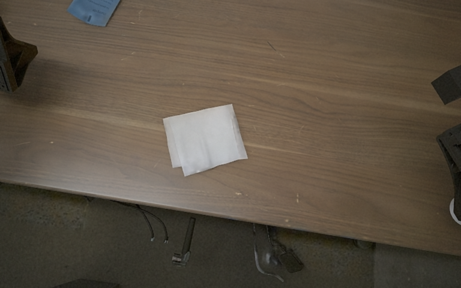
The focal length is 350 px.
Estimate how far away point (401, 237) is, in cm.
50.6
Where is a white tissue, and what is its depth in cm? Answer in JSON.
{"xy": [210, 133], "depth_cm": 52.2}
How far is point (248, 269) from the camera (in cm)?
130.9
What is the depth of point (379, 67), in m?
0.576
